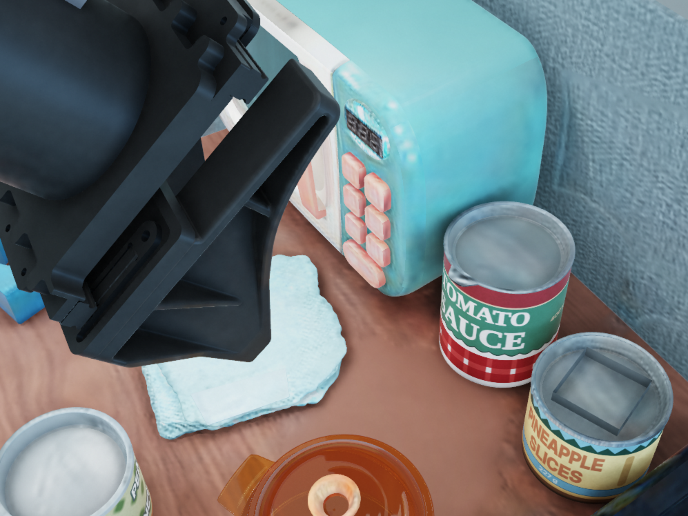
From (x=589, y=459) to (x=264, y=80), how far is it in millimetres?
293

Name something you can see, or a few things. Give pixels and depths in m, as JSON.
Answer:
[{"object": "pineapple can", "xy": [599, 479], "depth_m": 0.469}]

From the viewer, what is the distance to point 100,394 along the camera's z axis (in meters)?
0.54

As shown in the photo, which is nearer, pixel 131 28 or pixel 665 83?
pixel 131 28

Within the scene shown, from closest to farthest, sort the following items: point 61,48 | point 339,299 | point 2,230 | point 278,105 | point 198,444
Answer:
point 61,48 < point 278,105 < point 2,230 < point 198,444 < point 339,299

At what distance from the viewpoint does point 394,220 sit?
0.51 metres

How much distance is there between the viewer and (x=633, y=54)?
1.545 ft

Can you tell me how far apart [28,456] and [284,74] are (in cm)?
29.6

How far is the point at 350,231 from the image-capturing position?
0.55 metres

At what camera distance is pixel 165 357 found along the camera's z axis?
291 mm

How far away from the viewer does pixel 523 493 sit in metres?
0.49

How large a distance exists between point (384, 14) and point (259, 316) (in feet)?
0.84

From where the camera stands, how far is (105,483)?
455mm

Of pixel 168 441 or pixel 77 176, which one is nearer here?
pixel 77 176

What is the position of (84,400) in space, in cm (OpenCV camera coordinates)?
(-14.9, 8.2, 54.2)

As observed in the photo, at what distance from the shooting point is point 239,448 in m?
0.52

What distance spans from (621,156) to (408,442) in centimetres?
19.3

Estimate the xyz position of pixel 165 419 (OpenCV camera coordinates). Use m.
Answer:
(-0.099, 0.090, 0.525)
